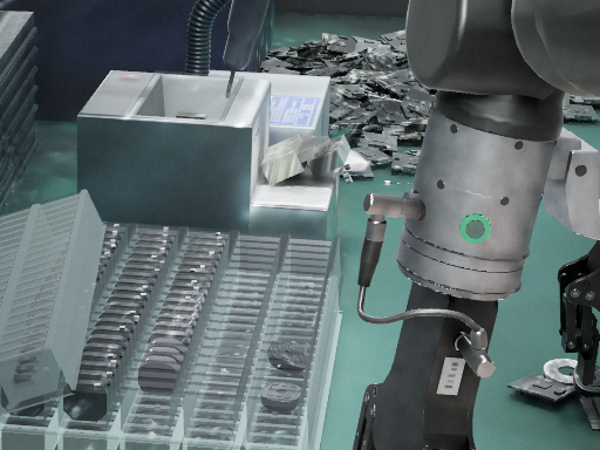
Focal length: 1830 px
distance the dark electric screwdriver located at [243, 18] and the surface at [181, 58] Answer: About 0.41 m
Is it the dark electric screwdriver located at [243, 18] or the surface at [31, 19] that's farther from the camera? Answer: The surface at [31, 19]
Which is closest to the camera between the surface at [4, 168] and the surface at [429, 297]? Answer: The surface at [429, 297]
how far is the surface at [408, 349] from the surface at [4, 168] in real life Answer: About 0.79 m
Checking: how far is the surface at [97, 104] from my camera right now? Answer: About 1.38 m
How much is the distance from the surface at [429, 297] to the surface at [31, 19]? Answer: About 0.93 m
